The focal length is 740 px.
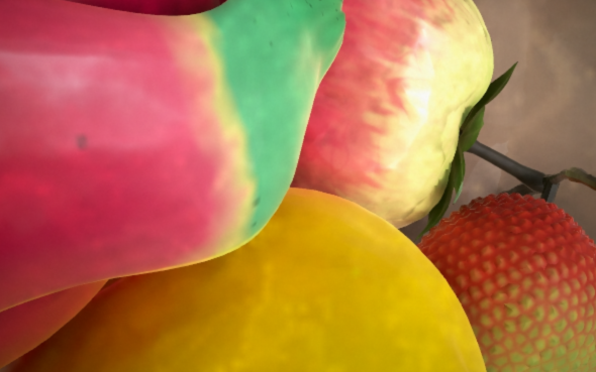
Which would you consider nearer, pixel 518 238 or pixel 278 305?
pixel 278 305

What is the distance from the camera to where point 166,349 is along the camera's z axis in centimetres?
7.3

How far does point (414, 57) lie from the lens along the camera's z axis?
0.12 m

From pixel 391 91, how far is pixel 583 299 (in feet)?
0.15

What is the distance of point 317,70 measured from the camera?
0.245 ft

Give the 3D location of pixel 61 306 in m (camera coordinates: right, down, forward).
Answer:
(-0.021, 0.011, 0.066)

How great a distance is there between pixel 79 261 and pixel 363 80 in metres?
0.07

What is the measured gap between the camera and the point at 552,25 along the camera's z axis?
0.17 m

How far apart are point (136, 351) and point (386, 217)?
0.223 feet

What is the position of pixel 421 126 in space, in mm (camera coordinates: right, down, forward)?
(21, -10, 123)

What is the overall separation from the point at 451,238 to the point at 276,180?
0.07 metres

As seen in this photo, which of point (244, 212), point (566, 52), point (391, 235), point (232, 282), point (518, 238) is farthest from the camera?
point (566, 52)

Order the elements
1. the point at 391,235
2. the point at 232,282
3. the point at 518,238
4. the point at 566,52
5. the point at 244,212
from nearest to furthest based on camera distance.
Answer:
the point at 244,212
the point at 232,282
the point at 391,235
the point at 518,238
the point at 566,52

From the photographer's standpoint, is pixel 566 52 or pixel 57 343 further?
pixel 566 52

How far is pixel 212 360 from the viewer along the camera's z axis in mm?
72

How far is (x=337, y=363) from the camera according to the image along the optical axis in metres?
0.07

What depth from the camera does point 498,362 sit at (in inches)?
4.72

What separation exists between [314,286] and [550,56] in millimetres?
115

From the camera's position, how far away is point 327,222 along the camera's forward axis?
0.313ft

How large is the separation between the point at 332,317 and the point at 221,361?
0.043 ft

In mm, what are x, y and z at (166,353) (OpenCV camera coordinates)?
(-13, 17, 73)

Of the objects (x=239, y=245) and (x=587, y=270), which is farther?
(x=587, y=270)

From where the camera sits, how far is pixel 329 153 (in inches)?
4.86
